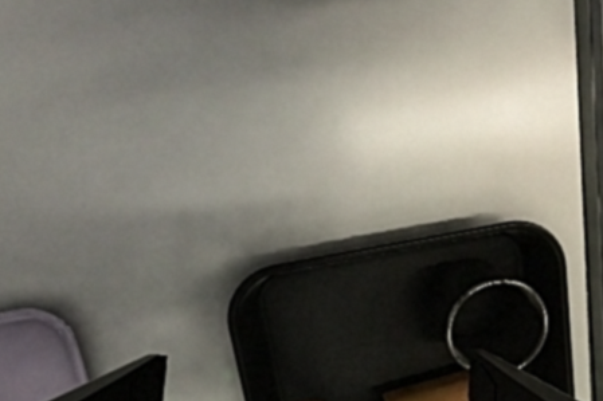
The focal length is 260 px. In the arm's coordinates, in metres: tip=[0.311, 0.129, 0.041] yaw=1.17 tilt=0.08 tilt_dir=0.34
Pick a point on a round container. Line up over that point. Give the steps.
Round container: at (520, 333)
Going straight down, the gripper lands at: (315, 231)
Error right in the picture ≈ 0.151 m
Error up in the picture ≈ -0.071 m
Picture right, in the arm's axes = (cos(yaw), sin(yaw)) = (cos(1.17), sin(1.17)) = (0.390, 0.921)
Picture up, in the arm's axes = (-sin(yaw), cos(yaw)) = (-0.921, 0.390)
Move = error right × picture right + error up × picture up = 0.151 × (0.390, 0.921) + (-0.071) × (-0.921, 0.390) = (0.124, 0.111) m
Goal = tip + move = (0.311, 0.129) + (0.124, 0.111) = (0.435, 0.240) m
Distance to move = √(0.124² + 0.111²) = 0.166 m
Already lined up (within 0.02 m)? 0.166 ≥ 0.02, so no
